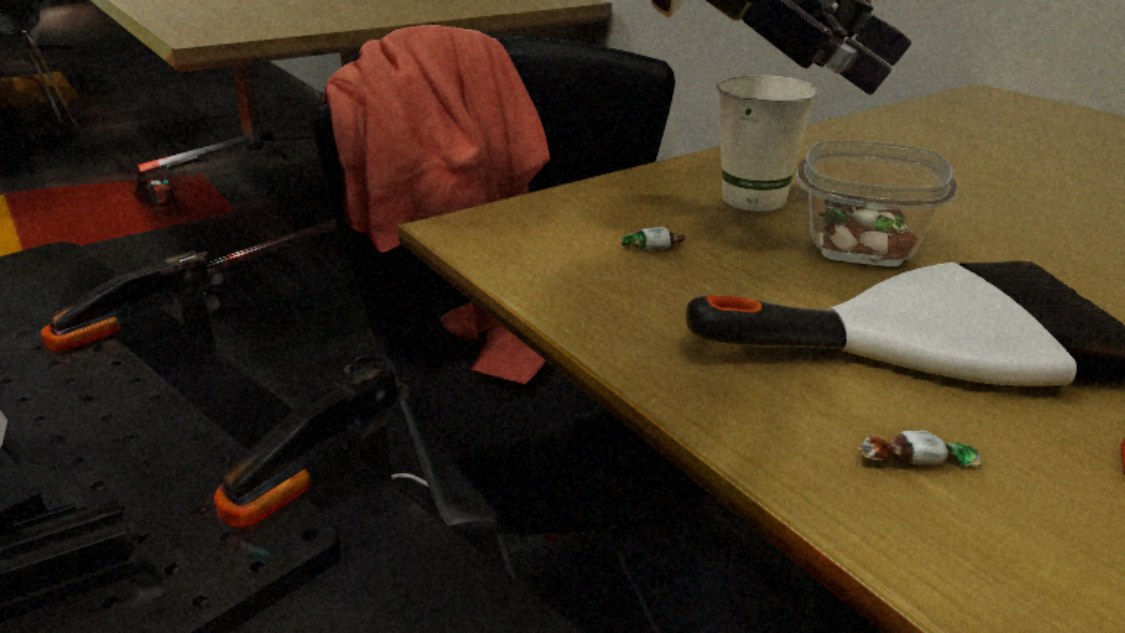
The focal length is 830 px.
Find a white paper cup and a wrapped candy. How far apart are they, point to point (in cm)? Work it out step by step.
White paper cup: pixel (774, 139), depth ≈ 73.2 cm
Wrapped candy: pixel (904, 449), depth ≈ 45.0 cm
Difference in the image plane ≈ 22.9 cm
Depth difference = 73.2 − 45.0 = 28.2 cm
Total distance = √(difference in the image plane² + depth difference²) = √(22.9² + 28.2²) = 36.3 cm
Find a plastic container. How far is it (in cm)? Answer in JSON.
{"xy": [897, 188], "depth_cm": 61.6}
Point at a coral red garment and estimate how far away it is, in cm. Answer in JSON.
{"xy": [409, 150], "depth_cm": 93.9}
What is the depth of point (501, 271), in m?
0.666
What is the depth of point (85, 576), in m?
0.338
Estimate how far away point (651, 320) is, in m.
0.598
